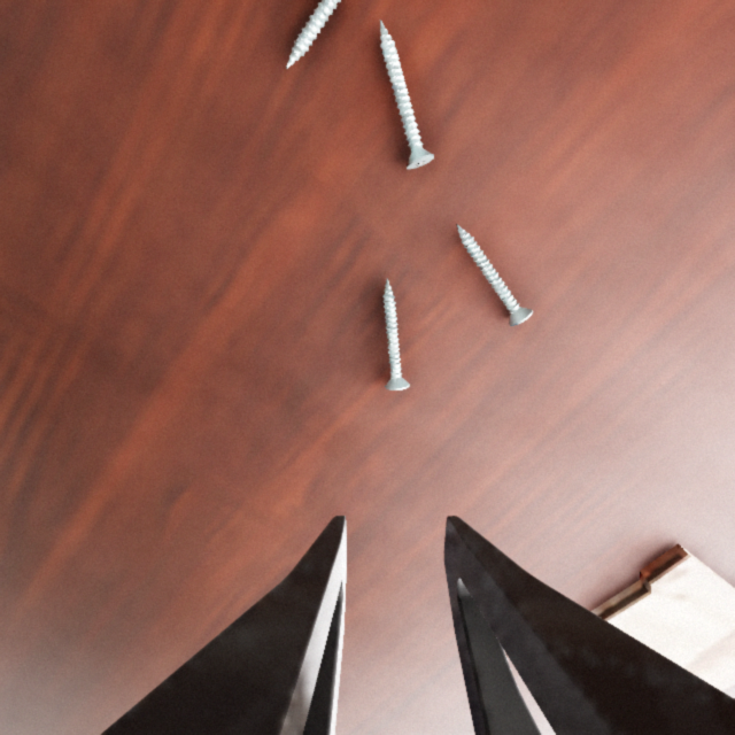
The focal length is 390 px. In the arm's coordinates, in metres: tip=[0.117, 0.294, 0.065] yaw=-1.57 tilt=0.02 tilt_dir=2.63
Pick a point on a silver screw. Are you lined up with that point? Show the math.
Silver screw: pixel (389, 306)
Spot straight below the gripper: (389, 456)
Gap right in the image ≈ -0.001 m
Gap up in the image ≈ 0.055 m
Image right, in the arm's axes = (cos(yaw), sin(yaw)) = (cos(-1.57), sin(-1.57)) = (0.001, -1.000)
Image up, in the arm's axes = (-sin(yaw), cos(yaw)) = (1.000, 0.001)
Move = gap right × image right + gap up × image up = -0.001 × (0.001, -1.000) + 0.055 × (1.000, 0.001) = (0.055, 0.001) m
New position = tip + move = (0.117, 0.294) + (0.055, 0.001) = (0.172, 0.295) m
Distance to move = √(0.055² + 0.001²) = 0.055 m
Lined up (within 0.02 m)? 0.055 ≥ 0.02, so no
